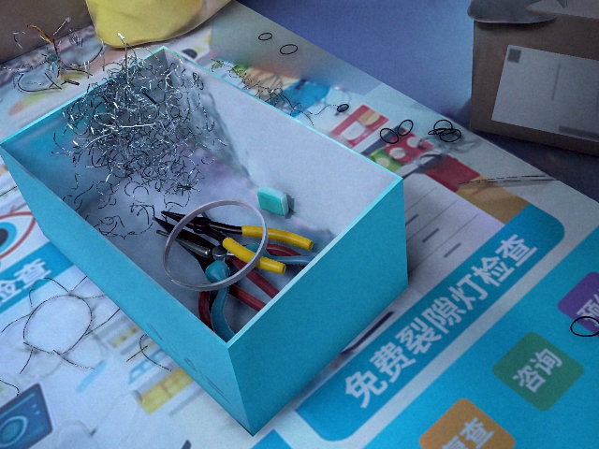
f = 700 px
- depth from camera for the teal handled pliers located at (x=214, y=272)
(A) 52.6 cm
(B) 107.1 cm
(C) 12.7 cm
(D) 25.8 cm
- (A)
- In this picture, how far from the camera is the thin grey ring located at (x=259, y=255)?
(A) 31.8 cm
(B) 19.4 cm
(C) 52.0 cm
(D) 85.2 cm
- (C)
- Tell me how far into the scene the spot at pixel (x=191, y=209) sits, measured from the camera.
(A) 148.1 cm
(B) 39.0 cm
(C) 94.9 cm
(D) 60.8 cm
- (D)
